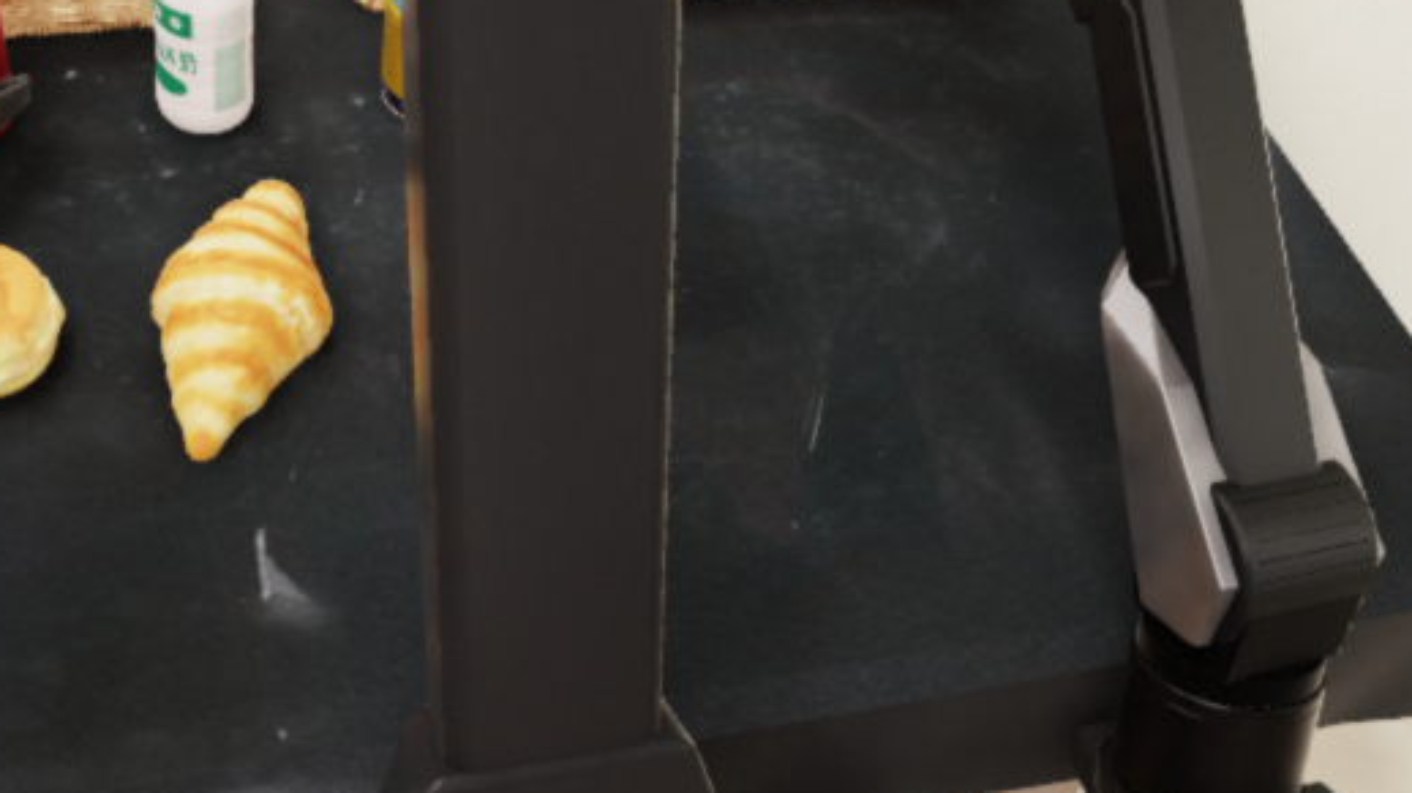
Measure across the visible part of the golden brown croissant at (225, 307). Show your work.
Physical size: about 7.6 cm
Endpoints: (172, 256), (291, 369)
Size in pixels = sqrt((291 - 172)^2 + (369 - 256)^2) = 164 px
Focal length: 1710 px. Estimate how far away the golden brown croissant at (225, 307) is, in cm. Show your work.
Depth = focal length * physical size / size in pixels = 1710 * 7.6 / 164 = 79.2 cm
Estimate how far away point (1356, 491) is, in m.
0.69
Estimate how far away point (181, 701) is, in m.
0.69
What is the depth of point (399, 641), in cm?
71.9
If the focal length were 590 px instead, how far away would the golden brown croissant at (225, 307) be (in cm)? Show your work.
Depth = focal length * physical size / size in pixels = 590 * 7.6 / 164 = 27.3 cm
